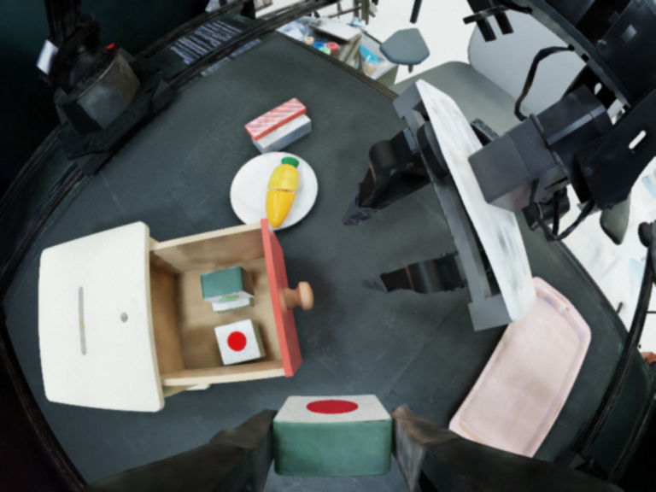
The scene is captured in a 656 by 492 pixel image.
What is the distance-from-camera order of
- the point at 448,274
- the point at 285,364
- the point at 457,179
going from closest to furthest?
the point at 457,179
the point at 448,274
the point at 285,364

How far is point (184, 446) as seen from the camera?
0.791 feet

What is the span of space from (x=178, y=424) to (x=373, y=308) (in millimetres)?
257

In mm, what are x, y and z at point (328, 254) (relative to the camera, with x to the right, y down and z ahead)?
(0, 10, 308)

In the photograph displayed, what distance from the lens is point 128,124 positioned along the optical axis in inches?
12.33

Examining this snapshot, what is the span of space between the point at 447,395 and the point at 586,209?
24.3 centimetres

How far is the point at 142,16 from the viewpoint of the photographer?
0.371m

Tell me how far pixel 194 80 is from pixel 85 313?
0.399m

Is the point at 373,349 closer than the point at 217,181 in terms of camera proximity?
Yes

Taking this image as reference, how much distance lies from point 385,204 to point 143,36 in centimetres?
64.8

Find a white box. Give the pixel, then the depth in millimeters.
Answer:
[133,303], 182 millimeters

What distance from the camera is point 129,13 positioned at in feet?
1.122

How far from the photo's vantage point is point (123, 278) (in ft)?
0.613

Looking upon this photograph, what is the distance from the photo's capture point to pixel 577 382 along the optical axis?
259 mm

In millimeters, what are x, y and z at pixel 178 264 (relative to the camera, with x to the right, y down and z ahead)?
(-146, 18, 254)

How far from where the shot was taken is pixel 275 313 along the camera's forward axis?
0.193m

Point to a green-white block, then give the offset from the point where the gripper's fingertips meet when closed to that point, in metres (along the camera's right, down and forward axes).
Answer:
(225,281), offset (-0.084, -0.034, 0.130)

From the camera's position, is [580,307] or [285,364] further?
[580,307]

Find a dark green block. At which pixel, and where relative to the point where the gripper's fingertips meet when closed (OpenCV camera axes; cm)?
[301, 451], offset (-1.0, 0.1, -1.8)

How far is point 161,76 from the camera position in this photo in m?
0.344
